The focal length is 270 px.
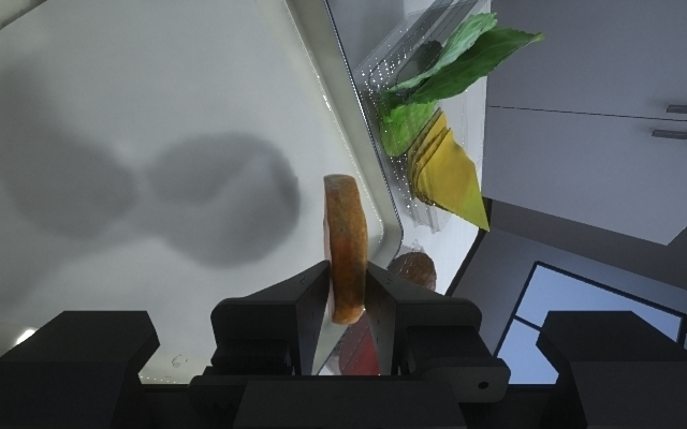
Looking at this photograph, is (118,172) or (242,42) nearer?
(118,172)

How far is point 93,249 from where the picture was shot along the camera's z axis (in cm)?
14.0

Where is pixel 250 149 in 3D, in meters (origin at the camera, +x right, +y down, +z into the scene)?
(-0.064, -0.045, 0.186)

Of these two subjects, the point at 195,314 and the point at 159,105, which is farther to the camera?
the point at 195,314

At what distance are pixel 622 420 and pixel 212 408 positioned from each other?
0.341 ft

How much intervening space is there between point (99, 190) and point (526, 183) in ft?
3.47

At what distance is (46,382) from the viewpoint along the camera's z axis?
0.214 ft

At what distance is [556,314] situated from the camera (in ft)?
0.27

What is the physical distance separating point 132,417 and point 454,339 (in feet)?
0.30

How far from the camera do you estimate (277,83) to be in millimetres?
185

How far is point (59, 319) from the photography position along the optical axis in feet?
0.26

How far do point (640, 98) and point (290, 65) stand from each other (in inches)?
30.25

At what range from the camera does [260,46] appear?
0.553 ft

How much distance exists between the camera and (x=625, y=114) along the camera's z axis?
0.60 m

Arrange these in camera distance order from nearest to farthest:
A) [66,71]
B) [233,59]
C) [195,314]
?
[66,71] → [233,59] → [195,314]

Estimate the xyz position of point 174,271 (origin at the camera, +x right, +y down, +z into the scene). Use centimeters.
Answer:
(-10.9, 3.7, 17.4)

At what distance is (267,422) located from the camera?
0.06 metres
